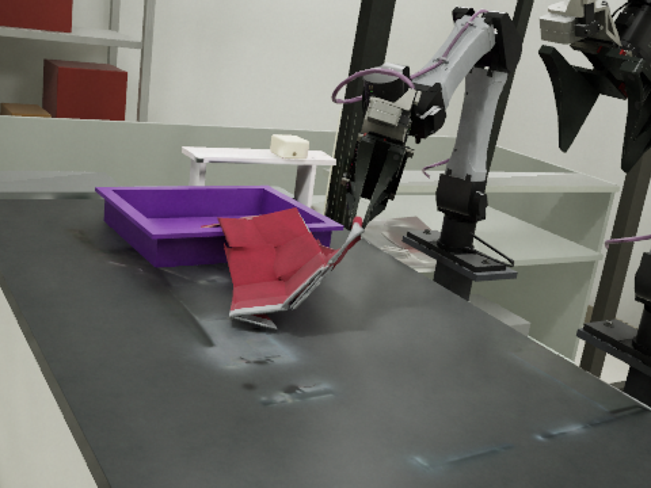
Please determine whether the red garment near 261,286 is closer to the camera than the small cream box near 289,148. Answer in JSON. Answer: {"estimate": true}
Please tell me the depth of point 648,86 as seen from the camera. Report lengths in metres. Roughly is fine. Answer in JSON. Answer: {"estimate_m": 0.8}
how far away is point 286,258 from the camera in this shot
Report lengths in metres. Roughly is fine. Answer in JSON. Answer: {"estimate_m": 1.2}
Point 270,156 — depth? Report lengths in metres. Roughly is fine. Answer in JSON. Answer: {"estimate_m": 1.7}
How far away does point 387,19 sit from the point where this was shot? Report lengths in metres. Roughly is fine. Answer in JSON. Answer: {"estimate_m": 1.8}
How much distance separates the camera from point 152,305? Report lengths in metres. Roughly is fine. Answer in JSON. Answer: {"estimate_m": 1.1}
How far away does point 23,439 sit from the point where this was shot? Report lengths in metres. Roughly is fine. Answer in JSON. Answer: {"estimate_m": 1.1}
